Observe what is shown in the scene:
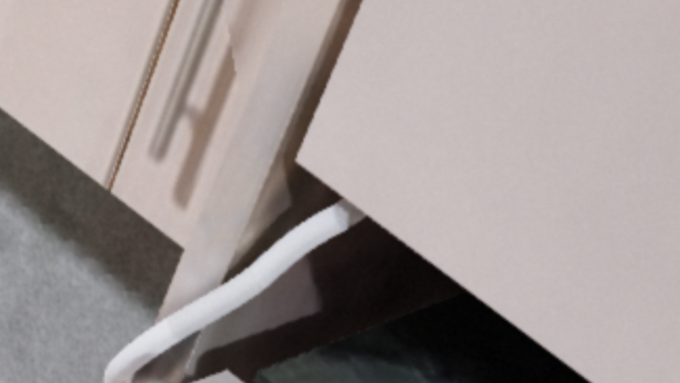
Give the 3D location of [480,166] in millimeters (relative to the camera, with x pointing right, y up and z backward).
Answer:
(41, 7, -455)

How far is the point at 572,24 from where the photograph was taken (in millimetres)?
432

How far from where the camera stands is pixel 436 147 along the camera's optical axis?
46.3 centimetres

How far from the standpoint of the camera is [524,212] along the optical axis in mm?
447

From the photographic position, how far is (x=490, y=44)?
44.9cm

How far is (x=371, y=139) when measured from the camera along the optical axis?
47.7 cm

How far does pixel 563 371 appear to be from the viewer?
0.576 meters

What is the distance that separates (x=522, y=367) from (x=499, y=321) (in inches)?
1.20

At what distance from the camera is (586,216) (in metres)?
0.435

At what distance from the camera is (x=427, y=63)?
46.2 centimetres

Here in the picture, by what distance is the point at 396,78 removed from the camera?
469mm

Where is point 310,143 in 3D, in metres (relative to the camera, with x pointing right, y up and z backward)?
(-0.009, 0.015, -0.492)

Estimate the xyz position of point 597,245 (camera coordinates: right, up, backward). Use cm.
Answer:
(7.2, -1.5, -43.4)
